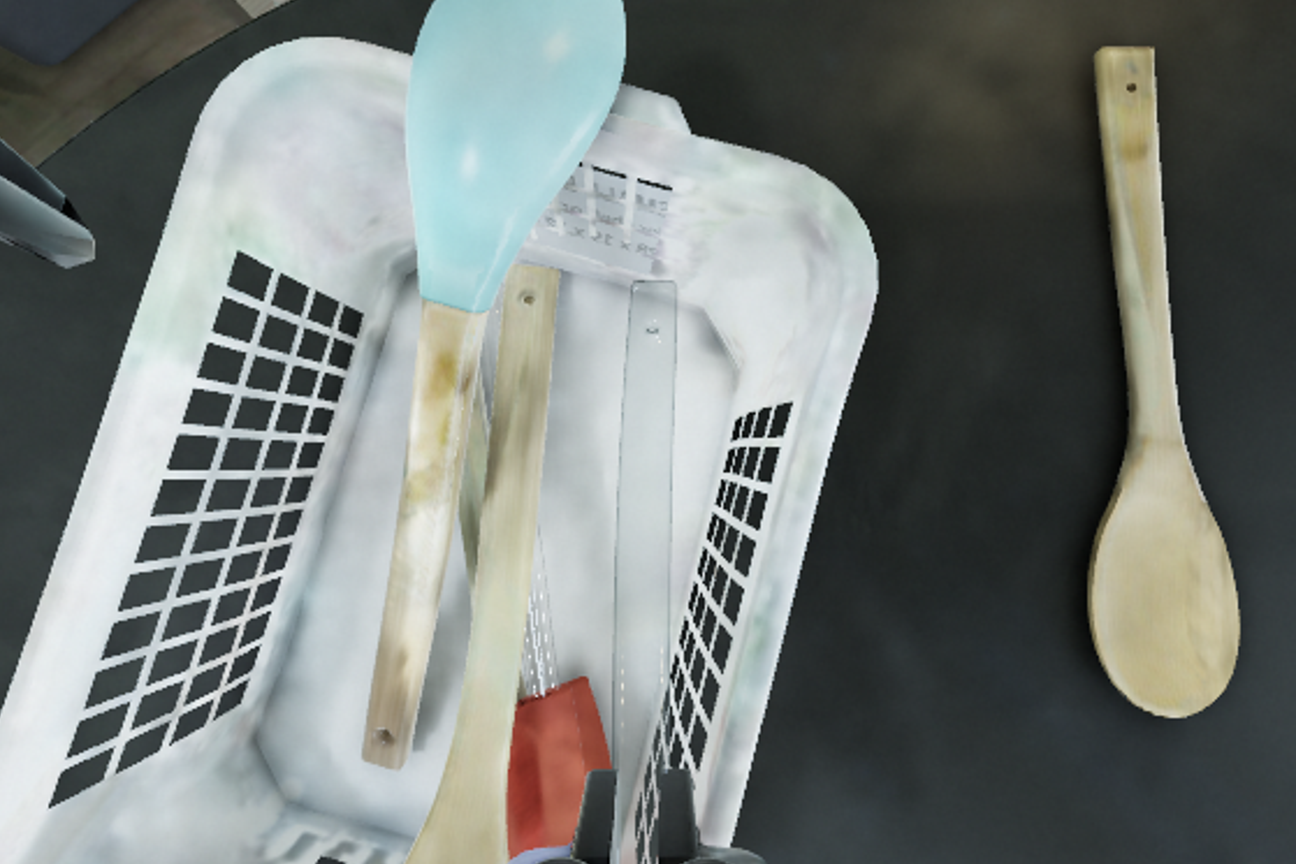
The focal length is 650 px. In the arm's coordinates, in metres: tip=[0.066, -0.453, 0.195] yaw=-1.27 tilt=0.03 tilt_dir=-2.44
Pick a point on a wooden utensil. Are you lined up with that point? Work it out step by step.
Wooden utensil: at (522, 362)
Going straight down, the gripper lands at: (643, 636)
Offset right in the picture ≈ -0.048 m
Offset up in the picture ≈ 0.115 m
Picture right, in the arm's axes = (cos(yaw), sin(yaw)) = (cos(-1.27), sin(-1.27)) = (0.296, -0.955)
Picture up, in the arm's axes = (-sin(yaw), cos(yaw)) = (0.955, 0.296)
Move = offset right × picture right + offset up × picture up = -0.048 × (0.296, -0.955) + 0.115 × (0.955, 0.296) = (0.096, 0.080) m
Goal = tip + move = (0.066, -0.453) + (0.096, 0.080) = (0.162, -0.373) m
Distance to move = √(0.096² + 0.080²) = 0.125 m
Lined up (within 0.02 m)? 0.125 ≥ 0.02, so no
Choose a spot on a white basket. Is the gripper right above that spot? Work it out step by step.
White basket: at (202, 835)
Going straight down, the gripper lands at: (643, 636)
Offset right in the picture ≈ -0.161 m
Offset up in the picture ≈ -0.059 m
Picture right, in the arm's axes = (cos(yaw), sin(yaw)) = (cos(-1.27), sin(-1.27)) = (0.296, -0.955)
Picture up, in the arm's axes = (-sin(yaw), cos(yaw)) = (0.955, 0.296)
Move = offset right × picture right + offset up × picture up = -0.161 × (0.296, -0.955) + (-0.059) × (0.955, 0.296) = (-0.104, 0.136) m
Goal = tip + move = (0.066, -0.453) + (-0.104, 0.136) = (-0.038, -0.317) m
Distance to move = √((-0.104)² + 0.136²) = 0.171 m
Lined up (within 0.02 m)? 0.171 ≥ 0.02, so no
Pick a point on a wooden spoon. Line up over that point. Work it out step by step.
Wooden spoon: at (1165, 617)
Going straight down, the gripper lands at: (643, 636)
Offset right in the picture ≈ 0.225 m
Offset up in the picture ≈ 0.008 m
Picture right, in the arm's axes = (cos(yaw), sin(yaw)) = (cos(-1.27), sin(-1.27)) = (0.296, -0.955)
Picture up, in the arm's axes = (-sin(yaw), cos(yaw)) = (0.955, 0.296)
Move = offset right × picture right + offset up × picture up = 0.225 × (0.296, -0.955) + 0.008 × (0.955, 0.296) = (0.074, -0.213) m
Goal = tip + move = (0.066, -0.453) + (0.074, -0.213) = (0.140, -0.666) m
Distance to move = √(0.074² + (-0.213)²) = 0.225 m
Lined up already (within 0.02 m)? 0.225 ≥ 0.02, so no
